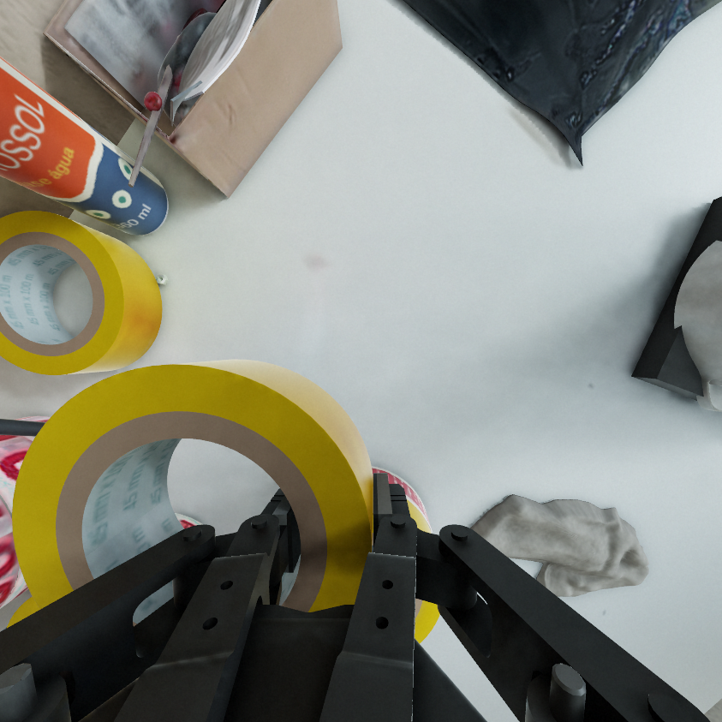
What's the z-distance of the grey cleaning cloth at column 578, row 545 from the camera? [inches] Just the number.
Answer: 10.0
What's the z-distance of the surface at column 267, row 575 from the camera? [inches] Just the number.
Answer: 2.9
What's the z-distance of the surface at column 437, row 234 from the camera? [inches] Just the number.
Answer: 10.8
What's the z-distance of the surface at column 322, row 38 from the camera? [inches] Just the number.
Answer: 10.0
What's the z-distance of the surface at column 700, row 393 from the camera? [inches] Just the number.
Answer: 9.5
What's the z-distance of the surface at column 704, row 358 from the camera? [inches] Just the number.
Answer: 9.1
